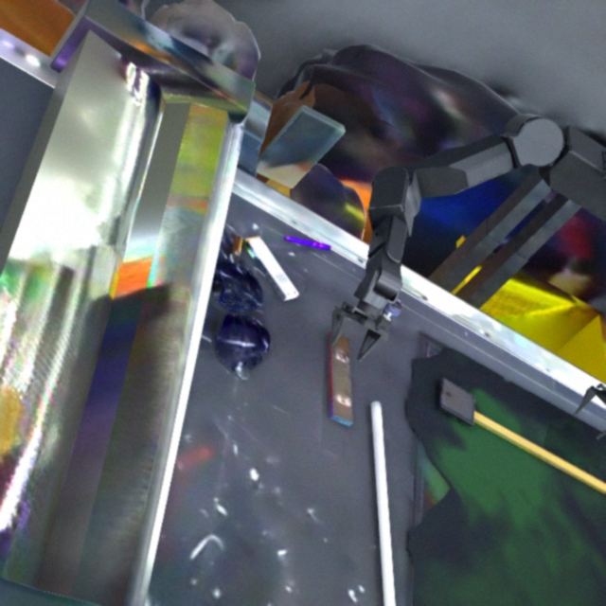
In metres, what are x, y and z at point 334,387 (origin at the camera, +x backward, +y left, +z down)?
(-3.438, -0.070, 0.187)

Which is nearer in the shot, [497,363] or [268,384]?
[268,384]

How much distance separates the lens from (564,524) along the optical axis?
3.625 metres

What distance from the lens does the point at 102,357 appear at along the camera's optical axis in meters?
2.929

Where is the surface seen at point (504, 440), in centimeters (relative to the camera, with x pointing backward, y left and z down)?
(-369.5, -47.7, 32.6)

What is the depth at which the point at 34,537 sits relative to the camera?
8.321 feet

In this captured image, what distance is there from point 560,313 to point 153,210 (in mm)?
2241

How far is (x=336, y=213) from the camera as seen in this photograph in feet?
15.866

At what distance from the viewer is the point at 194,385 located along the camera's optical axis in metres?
3.205

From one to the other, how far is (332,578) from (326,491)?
0.213m

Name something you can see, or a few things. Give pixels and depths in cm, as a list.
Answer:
- long white rod (383, 522): 324.0 cm
- long yellow strip (479, 419): 367.7 cm
- grey square block (452, 393): 366.3 cm
- white remote control (261, 251): 359.4 cm
- long brown block (338, 351): 352.6 cm

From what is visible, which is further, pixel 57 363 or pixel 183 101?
pixel 183 101

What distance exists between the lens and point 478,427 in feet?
12.040

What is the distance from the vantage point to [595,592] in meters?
3.528

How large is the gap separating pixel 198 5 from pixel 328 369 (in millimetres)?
1653

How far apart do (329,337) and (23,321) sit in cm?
94.5

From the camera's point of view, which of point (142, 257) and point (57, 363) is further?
point (142, 257)

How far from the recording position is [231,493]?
3.070 meters
